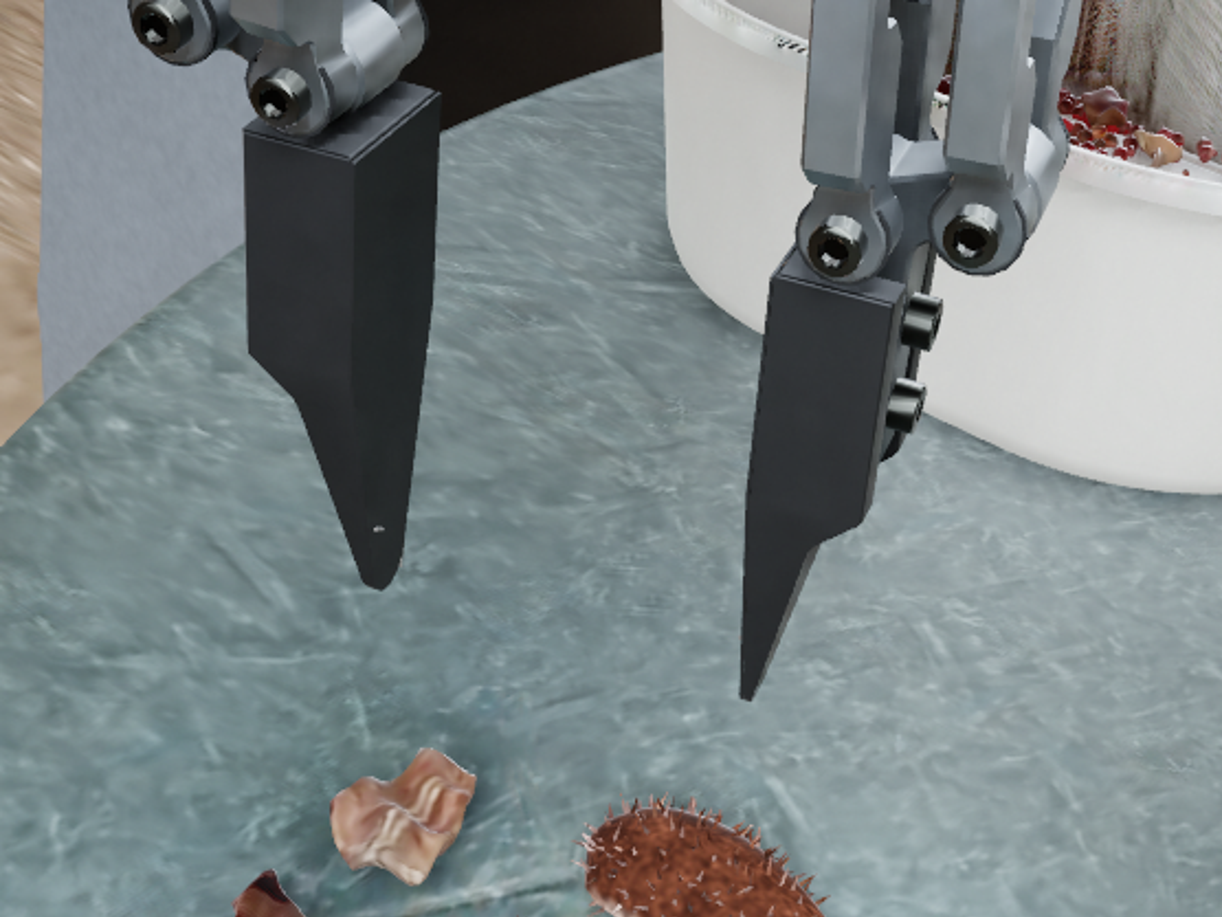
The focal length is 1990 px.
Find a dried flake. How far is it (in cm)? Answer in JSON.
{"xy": [370, 814], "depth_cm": 31.6}
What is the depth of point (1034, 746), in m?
0.36
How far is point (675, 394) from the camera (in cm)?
44.2
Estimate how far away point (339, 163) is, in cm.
20.1
